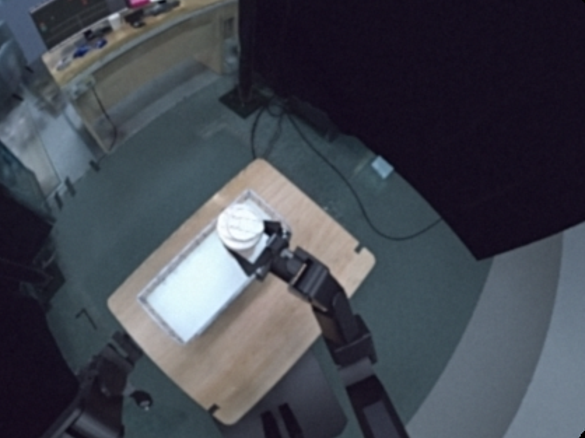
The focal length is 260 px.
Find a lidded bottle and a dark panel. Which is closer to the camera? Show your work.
Lidded bottle: pixel (247, 232), depth ≈ 43.2 cm
Dark panel: pixel (297, 111), depth ≈ 180.5 cm
Depths: 43.2 < 180.5
Closer to the camera: lidded bottle
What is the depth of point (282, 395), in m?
1.058
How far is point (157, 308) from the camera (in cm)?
58.0
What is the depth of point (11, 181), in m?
1.065
